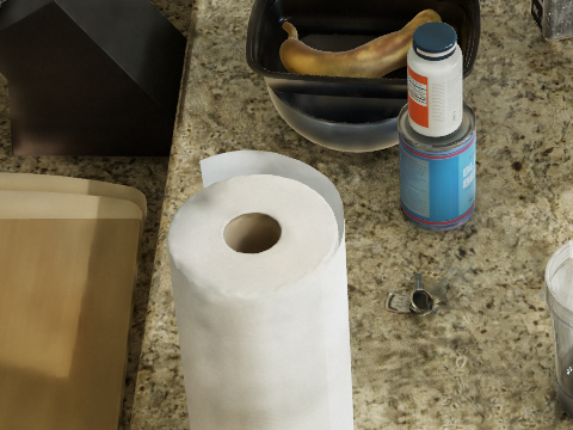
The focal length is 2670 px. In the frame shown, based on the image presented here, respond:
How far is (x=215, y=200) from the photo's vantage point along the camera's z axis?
221.0 cm

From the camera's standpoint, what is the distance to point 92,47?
8.902 feet

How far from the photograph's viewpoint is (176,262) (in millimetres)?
2162

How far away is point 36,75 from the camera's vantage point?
9.009ft

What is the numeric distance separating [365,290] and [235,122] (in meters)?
0.269

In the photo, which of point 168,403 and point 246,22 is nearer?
point 168,403

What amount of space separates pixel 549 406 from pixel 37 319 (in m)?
0.532

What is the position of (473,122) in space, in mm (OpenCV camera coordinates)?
(176, -87, 2512)

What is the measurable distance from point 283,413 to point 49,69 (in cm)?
63.8

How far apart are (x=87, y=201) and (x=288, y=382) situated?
57.9cm

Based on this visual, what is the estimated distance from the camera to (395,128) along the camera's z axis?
2.592m

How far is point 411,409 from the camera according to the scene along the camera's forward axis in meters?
2.411

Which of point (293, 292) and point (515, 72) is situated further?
point (515, 72)

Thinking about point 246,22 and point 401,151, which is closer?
point 401,151

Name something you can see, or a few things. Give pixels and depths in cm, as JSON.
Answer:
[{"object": "white paper towel roll", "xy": [267, 303], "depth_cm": 214.1}, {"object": "blue can", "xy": [441, 174], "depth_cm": 251.0}]

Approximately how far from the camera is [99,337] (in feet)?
8.528

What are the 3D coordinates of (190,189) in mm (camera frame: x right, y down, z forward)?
(-94, -25, 2623)

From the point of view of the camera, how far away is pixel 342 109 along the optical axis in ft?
8.783
